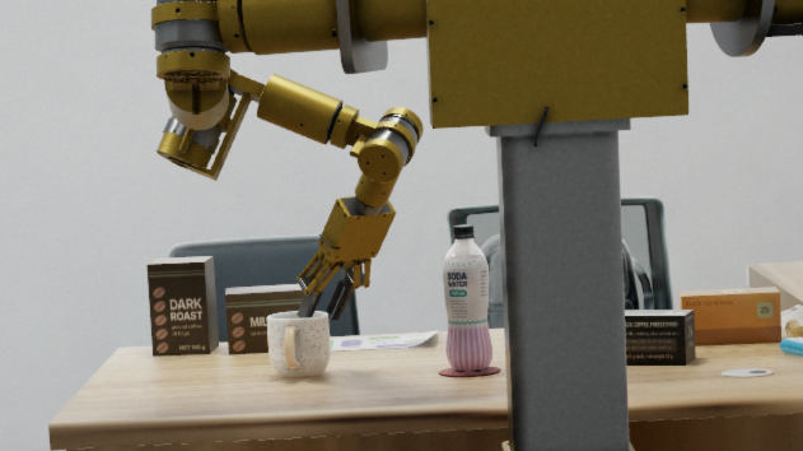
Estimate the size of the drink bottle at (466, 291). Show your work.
Real size ≈ 19.7 cm
Opposite edges: (464, 235), (469, 370)
Size in pixels = √((469 − 464)² + (370 − 235)²) = 135 px
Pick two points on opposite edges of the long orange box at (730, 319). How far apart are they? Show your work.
Real size ≈ 8.7 cm
Opposite edges: (729, 289), (731, 345)
Size in pixels = √((731 − 729)² + (345 − 289)²) = 56 px
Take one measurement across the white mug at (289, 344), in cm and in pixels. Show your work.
Real size ≈ 9.1 cm
Opposite edges: (268, 344), (329, 344)
Size in pixels = 329 − 268 = 61 px
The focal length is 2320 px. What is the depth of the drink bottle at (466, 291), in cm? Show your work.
Depth = focal length × real size ÷ size in pixels = 2320 × 19.7 ÷ 135 = 338.5 cm
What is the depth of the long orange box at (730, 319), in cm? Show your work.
Depth = focal length × real size ÷ size in pixels = 2320 × 8.7 ÷ 56 = 360.4 cm
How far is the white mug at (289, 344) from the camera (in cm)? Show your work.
Depth = focal length × real size ÷ size in pixels = 2320 × 9.1 ÷ 61 = 346.1 cm
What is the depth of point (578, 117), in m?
2.774
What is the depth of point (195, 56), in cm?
288.0
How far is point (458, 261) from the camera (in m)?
3.379
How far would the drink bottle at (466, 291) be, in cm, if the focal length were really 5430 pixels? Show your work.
Depth = focal length × real size ÷ size in pixels = 5430 × 19.7 ÷ 135 = 792.4 cm
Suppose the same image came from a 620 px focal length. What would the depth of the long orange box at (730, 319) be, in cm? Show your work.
Depth = focal length × real size ÷ size in pixels = 620 × 8.7 ÷ 56 = 96.3 cm
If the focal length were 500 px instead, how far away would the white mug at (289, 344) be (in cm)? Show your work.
Depth = focal length × real size ÷ size in pixels = 500 × 9.1 ÷ 61 = 74.6 cm
